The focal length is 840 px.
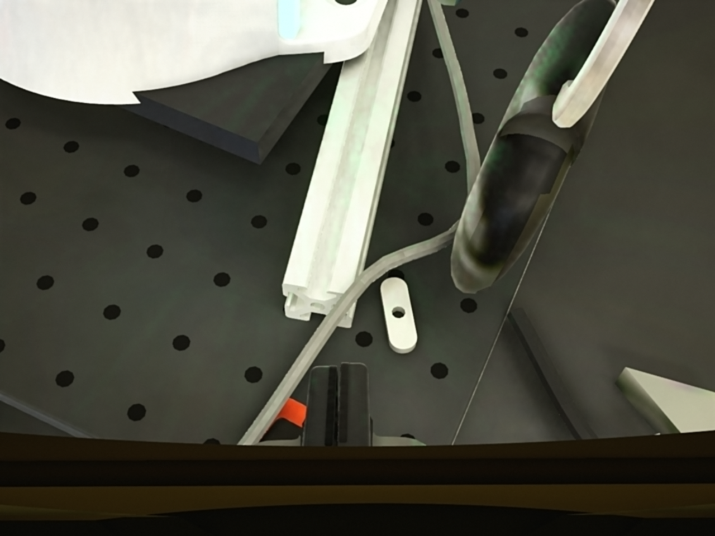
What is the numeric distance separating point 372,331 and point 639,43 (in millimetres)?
180

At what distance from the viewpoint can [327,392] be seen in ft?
0.603

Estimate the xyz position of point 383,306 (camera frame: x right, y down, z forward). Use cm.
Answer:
(0.8, 1.2, 26.4)

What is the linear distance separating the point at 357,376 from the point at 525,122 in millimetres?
72

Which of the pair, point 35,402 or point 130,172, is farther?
point 130,172

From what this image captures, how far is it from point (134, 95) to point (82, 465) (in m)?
0.268

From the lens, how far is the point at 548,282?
285 mm

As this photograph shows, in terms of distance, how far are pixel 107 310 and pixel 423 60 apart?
15.3 centimetres

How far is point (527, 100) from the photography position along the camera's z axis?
0.186m

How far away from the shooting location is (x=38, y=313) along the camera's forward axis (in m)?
0.264

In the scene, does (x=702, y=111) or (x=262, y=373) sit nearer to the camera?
(x=262, y=373)

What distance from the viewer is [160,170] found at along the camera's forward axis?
29.5cm

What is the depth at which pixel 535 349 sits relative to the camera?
0.254 m

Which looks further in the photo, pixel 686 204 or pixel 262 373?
pixel 686 204

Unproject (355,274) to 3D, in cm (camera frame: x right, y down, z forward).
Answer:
(-0.1, 0.2, 24.9)

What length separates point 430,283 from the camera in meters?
0.272

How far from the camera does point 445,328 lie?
0.865 ft
